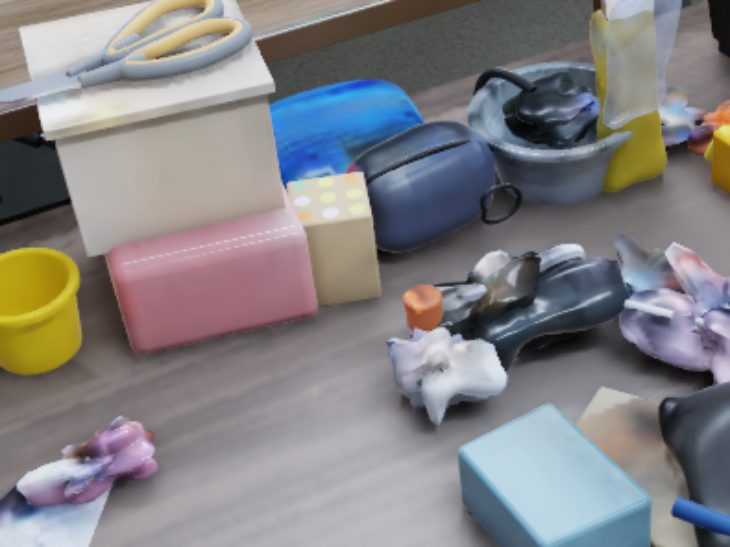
Find the depth of the translucent packet at [644, 47].
Options: 46.0 centimetres | 100.5 centimetres | 21.0 centimetres
100.5 centimetres
delta depth point [531, 311] vs point [706, 534]?
Options: 31.3 centimetres | 14.2 centimetres | 9.6 centimetres | 21.1 centimetres
14.2 centimetres
distance the translucent packet at [644, 47] and the purple foil at [717, 294]
Options: 17.2 centimetres | 8.5 centimetres
17.2 centimetres
Find the depth of the purple foil at [717, 294].
Options: 176.6 centimetres | 98.4 centimetres
98.4 centimetres
I want to know how far point [477, 422] is from the camera.
Options: 28.6 centimetres | 97.2 centimetres | 52.8 centimetres
97.2 centimetres
